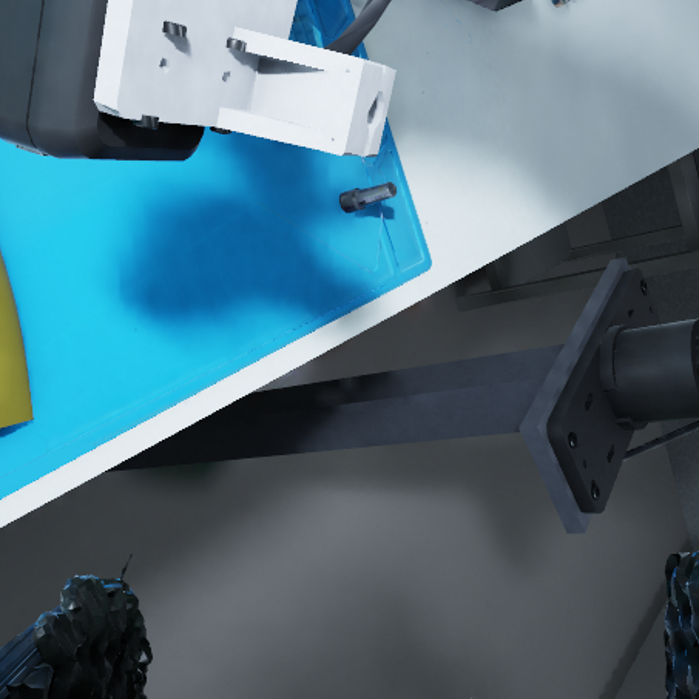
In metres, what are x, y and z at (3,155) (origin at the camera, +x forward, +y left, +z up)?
(0.282, 0.108, 0.061)

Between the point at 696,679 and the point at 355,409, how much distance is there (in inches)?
24.05

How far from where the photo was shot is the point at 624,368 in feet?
1.810

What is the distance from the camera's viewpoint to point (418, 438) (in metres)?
0.680

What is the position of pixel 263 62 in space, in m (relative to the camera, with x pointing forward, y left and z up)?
(0.183, 0.018, 0.060)

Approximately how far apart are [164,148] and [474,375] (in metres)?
0.482

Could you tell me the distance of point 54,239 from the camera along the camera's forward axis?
11.53 inches

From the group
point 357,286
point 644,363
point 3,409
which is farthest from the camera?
point 644,363

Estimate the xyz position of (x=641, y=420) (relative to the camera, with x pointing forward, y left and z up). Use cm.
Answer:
(56.4, -18.8, -4.6)

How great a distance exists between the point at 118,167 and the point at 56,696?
0.861ft

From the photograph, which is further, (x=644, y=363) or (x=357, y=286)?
(x=644, y=363)

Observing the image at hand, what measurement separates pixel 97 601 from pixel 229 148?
0.960ft

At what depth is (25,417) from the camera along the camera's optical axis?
27.3cm

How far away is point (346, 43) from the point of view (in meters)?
0.239

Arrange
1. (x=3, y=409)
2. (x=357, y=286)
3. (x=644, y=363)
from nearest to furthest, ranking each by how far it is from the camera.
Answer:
(x=3, y=409) < (x=357, y=286) < (x=644, y=363)

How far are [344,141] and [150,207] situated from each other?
0.163 meters

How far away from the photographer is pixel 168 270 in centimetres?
32.8

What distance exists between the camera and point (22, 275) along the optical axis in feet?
0.927

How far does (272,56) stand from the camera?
0.175 meters

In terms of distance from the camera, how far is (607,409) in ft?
1.832

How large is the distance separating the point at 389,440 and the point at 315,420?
0.220 ft

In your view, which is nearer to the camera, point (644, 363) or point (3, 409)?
point (3, 409)
